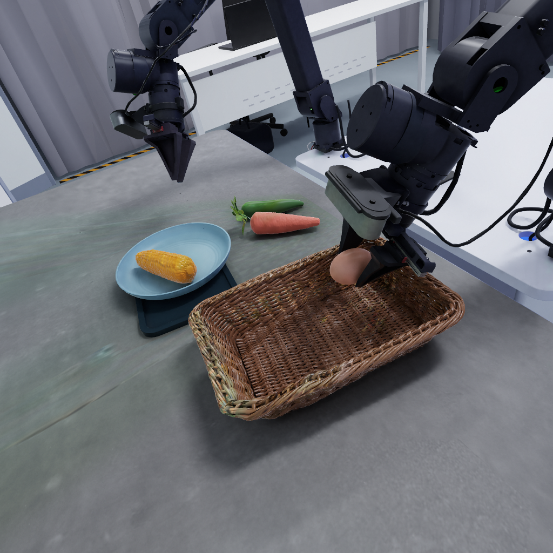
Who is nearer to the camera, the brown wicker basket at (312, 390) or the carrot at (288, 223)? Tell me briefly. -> The brown wicker basket, it seems.
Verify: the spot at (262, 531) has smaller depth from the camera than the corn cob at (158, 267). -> yes
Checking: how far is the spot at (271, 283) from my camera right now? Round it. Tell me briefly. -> The depth is 55 cm.
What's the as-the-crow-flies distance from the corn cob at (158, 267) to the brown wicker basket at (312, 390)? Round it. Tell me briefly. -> 36 cm
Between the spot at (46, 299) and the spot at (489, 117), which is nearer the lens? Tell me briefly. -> The spot at (489, 117) is closer to the camera.
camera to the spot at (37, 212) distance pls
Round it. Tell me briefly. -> The depth is 104 cm.
